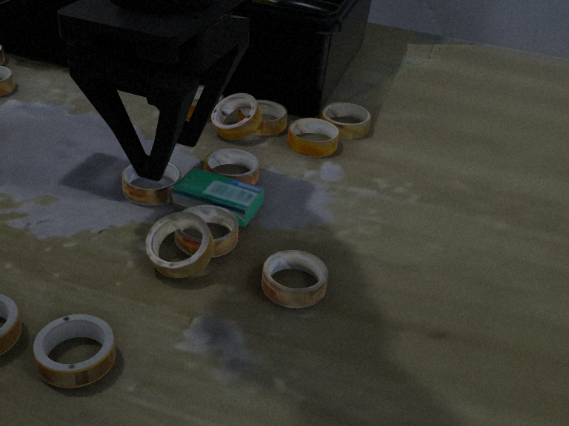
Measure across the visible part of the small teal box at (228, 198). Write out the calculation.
Actual span: about 5.3 cm
Opposite edges: (175, 183), (258, 208)
Span in pixels = sqrt((258 - 175)^2 + (208 - 183)^2) = 87 px
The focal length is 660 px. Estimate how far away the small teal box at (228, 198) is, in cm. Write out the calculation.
Distance from the camera = focal length * actual span / span in pixels = 660 * 5.3 / 87 = 40.2 cm
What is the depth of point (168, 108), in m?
0.34
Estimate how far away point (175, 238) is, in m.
0.38
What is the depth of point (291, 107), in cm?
52.0
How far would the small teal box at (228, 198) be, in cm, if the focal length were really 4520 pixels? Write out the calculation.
Distance from the camera = focal length * actual span / span in pixels = 4520 * 5.3 / 87 = 275.4 cm
